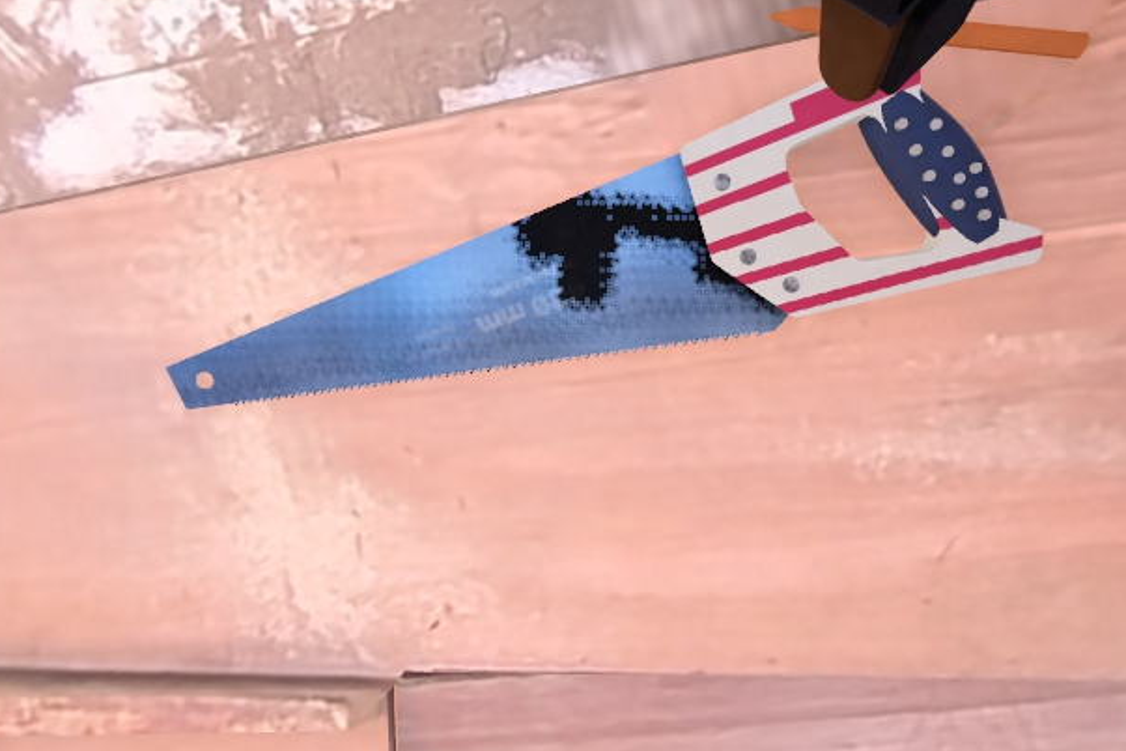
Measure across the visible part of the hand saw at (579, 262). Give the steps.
Real span ≈ 53.3 cm
Edges: (166, 371), (983, 157)
Span in pixels = √((983 − 166)² + (371 − 157)²) = 845 px
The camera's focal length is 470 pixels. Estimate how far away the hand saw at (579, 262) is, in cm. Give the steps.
Distance from the camera = focal length × real span / span in pixels = 470 × 53.3 / 845 = 29.6 cm
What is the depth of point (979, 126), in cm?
24.1
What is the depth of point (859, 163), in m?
0.253
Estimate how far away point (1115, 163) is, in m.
0.236
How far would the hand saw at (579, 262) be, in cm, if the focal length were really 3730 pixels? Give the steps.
Distance from the camera = focal length × real span / span in pixels = 3730 × 53.3 / 845 = 235.3 cm
